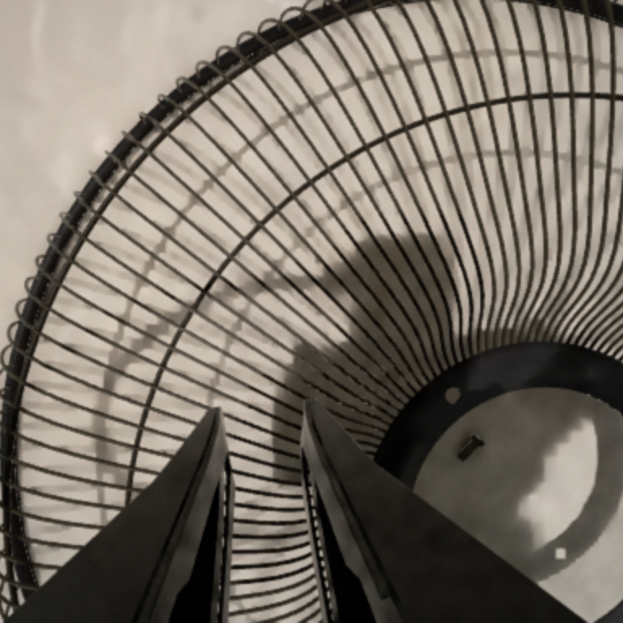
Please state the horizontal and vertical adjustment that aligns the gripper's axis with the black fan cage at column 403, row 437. right by 6.0 cm; down by 4.4 cm
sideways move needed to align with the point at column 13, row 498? left by 13.8 cm
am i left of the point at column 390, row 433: yes
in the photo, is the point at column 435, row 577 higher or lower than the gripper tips lower
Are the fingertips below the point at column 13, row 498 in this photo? no
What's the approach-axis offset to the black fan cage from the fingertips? 3.1 cm
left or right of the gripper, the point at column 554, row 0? right
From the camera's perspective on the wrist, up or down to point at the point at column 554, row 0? up
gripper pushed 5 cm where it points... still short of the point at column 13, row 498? yes
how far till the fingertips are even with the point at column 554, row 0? 16.0 cm
